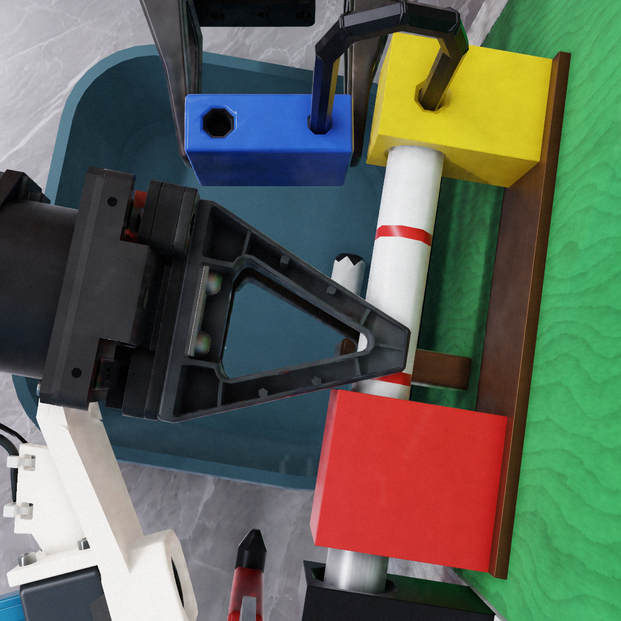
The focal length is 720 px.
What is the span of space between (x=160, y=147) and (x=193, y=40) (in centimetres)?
14.1

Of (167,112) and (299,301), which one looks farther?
(167,112)

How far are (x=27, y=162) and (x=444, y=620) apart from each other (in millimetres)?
351

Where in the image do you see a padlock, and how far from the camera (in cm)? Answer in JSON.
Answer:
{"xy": [268, 122], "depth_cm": 25.3}

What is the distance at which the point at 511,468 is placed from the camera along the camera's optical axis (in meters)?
0.219

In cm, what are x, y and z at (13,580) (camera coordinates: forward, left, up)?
(21.0, 8.7, -7.9)

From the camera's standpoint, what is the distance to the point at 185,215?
0.664 ft

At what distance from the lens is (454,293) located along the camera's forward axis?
34.5 centimetres

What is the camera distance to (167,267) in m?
0.210

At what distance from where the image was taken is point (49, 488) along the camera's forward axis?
0.226 meters

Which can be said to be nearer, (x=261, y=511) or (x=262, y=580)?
(x=262, y=580)

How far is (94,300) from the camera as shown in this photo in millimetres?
187

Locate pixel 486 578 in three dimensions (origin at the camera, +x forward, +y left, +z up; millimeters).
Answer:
(234, -57, -87)

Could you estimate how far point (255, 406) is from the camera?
1.376 ft

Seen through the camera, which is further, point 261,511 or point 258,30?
point 258,30

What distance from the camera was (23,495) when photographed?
226 mm

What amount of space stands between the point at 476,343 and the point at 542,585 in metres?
0.118

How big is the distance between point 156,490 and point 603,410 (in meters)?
0.302
